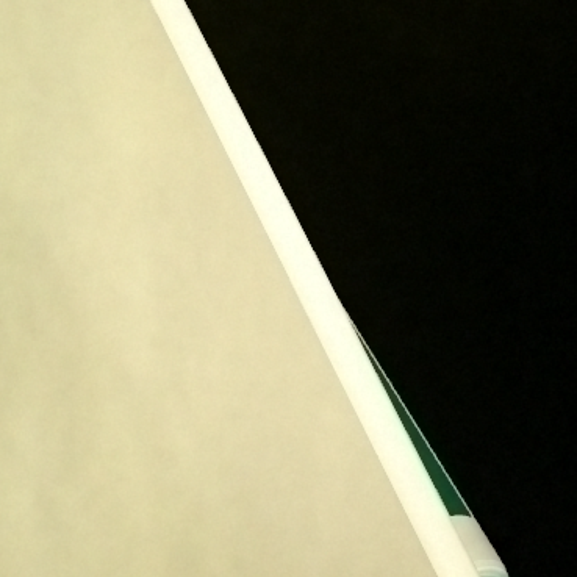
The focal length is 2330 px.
Looking through the camera, the spot at pixel (269, 393) is about 0.231m away.
The 3D distance between the spot at pixel (252, 2) and the spot at pixel (269, 393) comes to 0.314m.
The depth gap between the spot at pixel (524, 557) and the farther spot at pixel (305, 22) is 0.108m.
The distance from the camera to the spot at pixel (330, 455) is 0.219m.
Measured from the camera, the spot at pixel (71, 533) is 0.289m away.
Relative to the camera, the spot at pixel (127, 313) sits at a depth of 0.266m.
From the lens, the spot at pixel (252, 2) is about 0.535m away.
